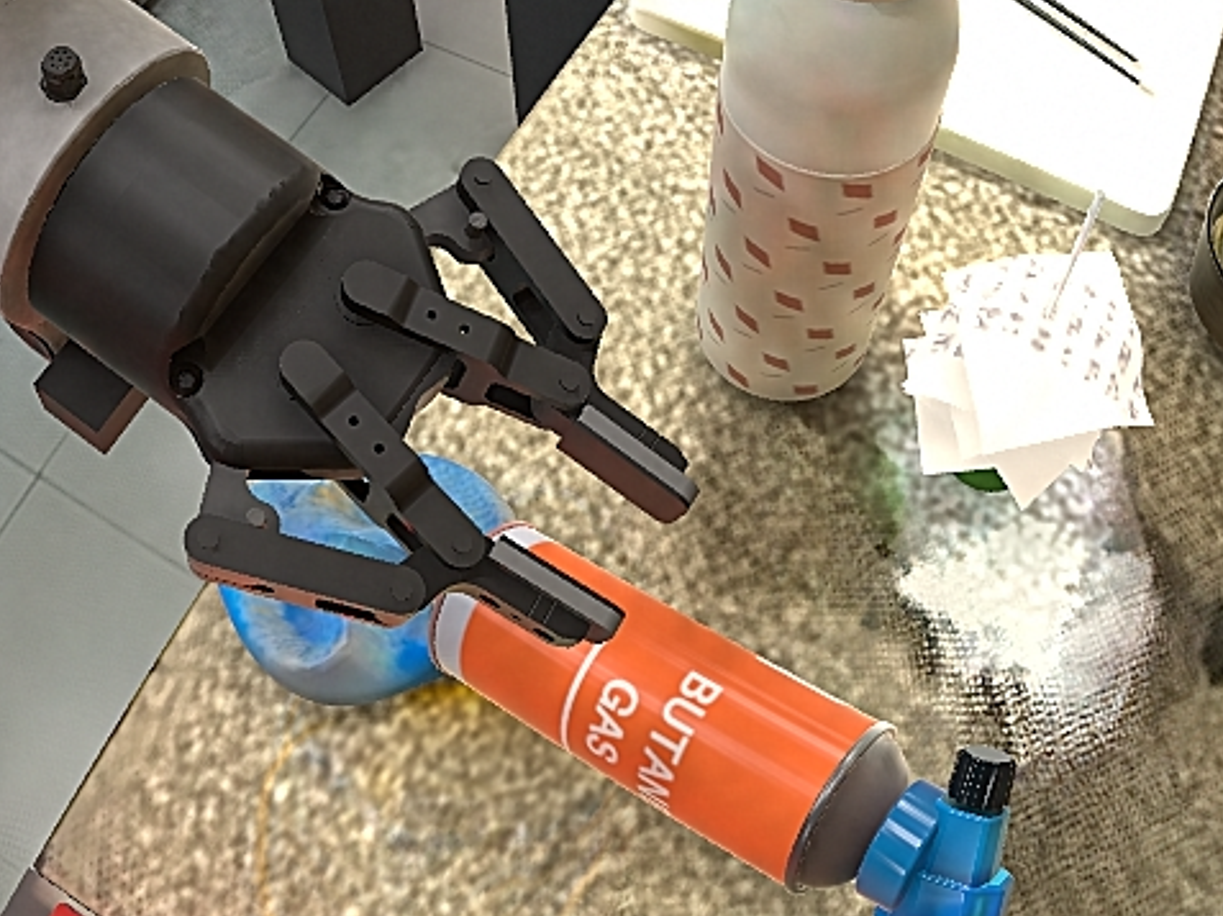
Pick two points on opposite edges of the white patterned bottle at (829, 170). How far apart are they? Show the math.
Actual size ~ 7.4 cm
Edge pixels: (713, 146), (919, 189)
Apparent size = sqrt((919 - 713)**2 + (189 - 146)**2) = 210 px
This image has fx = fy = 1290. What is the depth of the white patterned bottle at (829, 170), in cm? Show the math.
Depth = focal length * actual size / apparent size = 1290 * 7.4 / 210 = 45.5 cm
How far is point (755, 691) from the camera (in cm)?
41.1
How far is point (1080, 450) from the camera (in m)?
0.466
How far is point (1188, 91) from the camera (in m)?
0.638
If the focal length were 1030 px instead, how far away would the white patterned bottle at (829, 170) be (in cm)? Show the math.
Depth = focal length * actual size / apparent size = 1030 * 7.4 / 210 = 36.3 cm
